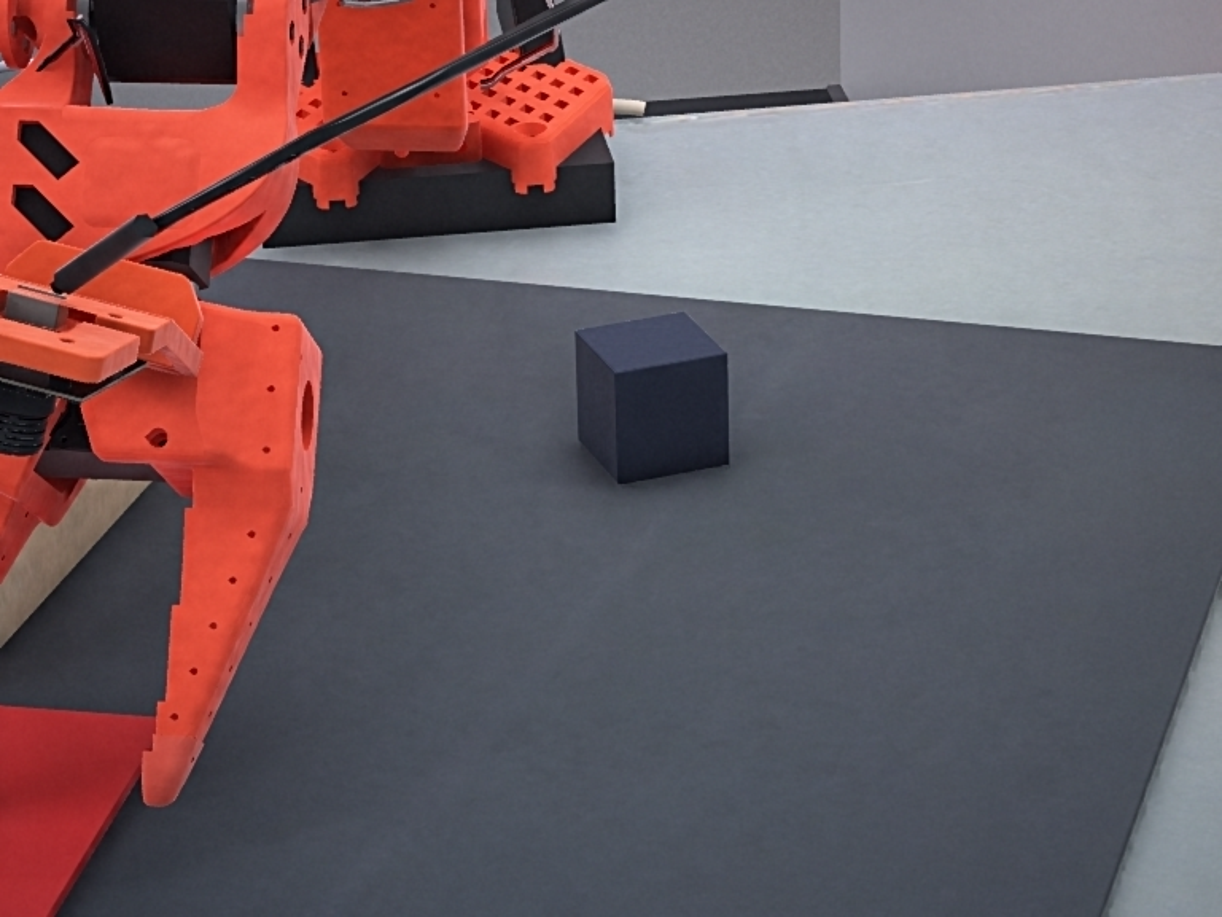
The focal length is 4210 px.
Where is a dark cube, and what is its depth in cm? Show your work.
Position in the image: (635, 389)
Edges: (639, 318), (666, 475)
Apparent size = √((666 − 639)² + (475 − 318)²) = 159 px
Actual size ≈ 4.1 cm
Distance from the camera = focal length × actual size / apparent size = 4210 × 4.1 / 159 = 108.6 cm
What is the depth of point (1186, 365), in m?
1.079
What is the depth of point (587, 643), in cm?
94.8
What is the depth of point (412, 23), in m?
1.127
